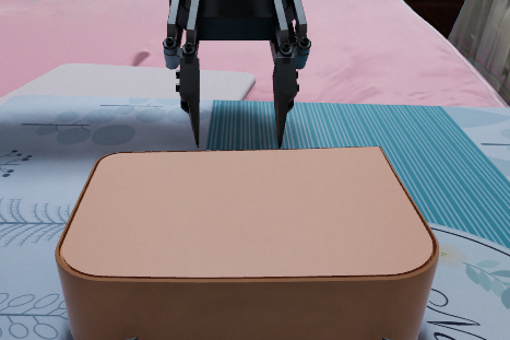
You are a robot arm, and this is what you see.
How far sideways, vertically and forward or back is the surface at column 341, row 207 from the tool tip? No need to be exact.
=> 2 in to the right; 2 in up; 1 in forward
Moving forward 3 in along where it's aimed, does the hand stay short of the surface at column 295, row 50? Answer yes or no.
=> yes
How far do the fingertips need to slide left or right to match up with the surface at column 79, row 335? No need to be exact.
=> 3 in to the left
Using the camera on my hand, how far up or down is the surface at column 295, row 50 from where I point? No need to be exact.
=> 6 in up
